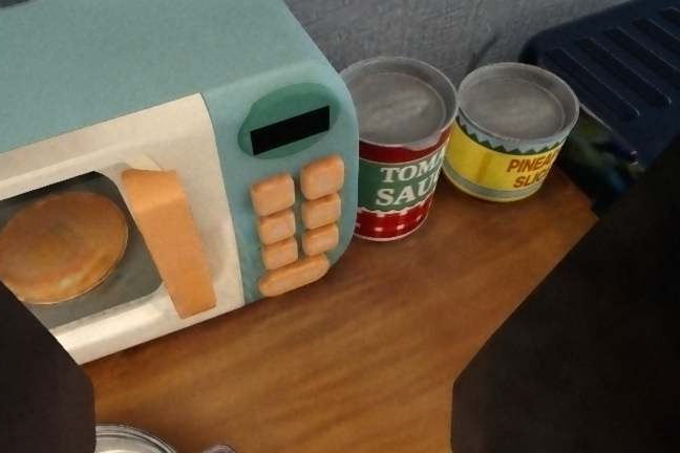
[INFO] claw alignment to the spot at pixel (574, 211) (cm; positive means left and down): [-18, 0]
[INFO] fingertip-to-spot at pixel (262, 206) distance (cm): 14
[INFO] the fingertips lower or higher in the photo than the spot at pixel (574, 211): lower
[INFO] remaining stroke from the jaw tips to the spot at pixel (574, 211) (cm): 25
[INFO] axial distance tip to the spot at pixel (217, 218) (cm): 15
